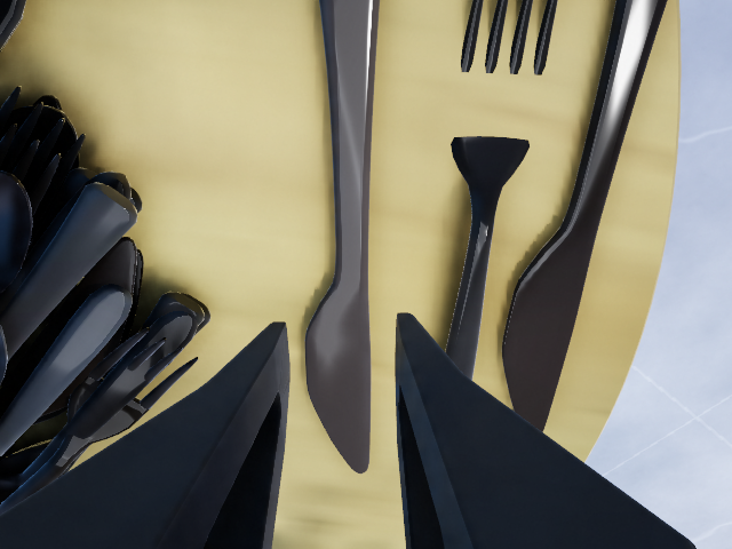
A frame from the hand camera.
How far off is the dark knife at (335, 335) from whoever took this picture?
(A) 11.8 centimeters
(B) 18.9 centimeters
B

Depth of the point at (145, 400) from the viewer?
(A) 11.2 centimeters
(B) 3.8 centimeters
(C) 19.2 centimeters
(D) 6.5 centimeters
C

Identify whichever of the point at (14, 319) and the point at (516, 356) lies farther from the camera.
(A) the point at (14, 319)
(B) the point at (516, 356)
B

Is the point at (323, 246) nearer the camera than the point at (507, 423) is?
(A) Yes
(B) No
B

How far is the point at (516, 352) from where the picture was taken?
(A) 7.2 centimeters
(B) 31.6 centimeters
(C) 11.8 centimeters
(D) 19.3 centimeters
D

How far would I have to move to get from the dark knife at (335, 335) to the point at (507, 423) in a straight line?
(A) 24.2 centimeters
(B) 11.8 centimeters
B

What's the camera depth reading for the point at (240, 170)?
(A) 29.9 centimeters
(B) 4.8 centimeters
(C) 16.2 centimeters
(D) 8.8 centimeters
C

